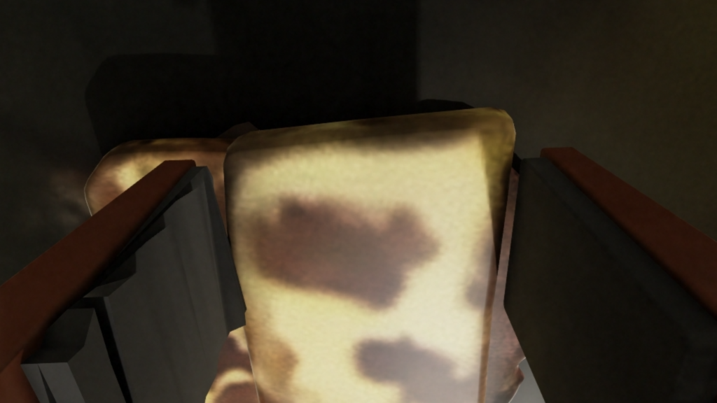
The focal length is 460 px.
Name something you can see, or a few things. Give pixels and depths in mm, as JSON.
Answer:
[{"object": "browned yellow cheese slice", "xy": [393, 297], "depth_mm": 72}]

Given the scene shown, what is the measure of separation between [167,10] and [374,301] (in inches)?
2.91

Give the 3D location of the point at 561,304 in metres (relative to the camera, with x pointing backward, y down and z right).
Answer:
(-0.050, 0.011, 0.022)

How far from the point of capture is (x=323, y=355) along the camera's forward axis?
0.253ft

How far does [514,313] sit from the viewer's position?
67 millimetres

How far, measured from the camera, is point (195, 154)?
9.2cm

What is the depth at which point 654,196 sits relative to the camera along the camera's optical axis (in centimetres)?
11.3

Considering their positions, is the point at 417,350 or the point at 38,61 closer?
the point at 417,350

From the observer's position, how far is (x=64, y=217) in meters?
0.117

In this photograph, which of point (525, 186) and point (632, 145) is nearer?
point (525, 186)

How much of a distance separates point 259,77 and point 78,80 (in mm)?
41

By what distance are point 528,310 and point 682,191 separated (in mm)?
79

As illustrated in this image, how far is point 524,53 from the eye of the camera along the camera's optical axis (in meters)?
0.099

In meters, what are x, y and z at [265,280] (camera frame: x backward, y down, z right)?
(-0.070, 0.012, -0.014)

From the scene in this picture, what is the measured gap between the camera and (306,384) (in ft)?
0.263

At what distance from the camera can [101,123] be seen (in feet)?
0.349

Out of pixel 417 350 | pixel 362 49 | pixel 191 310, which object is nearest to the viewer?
pixel 191 310

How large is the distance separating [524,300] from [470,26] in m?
0.061
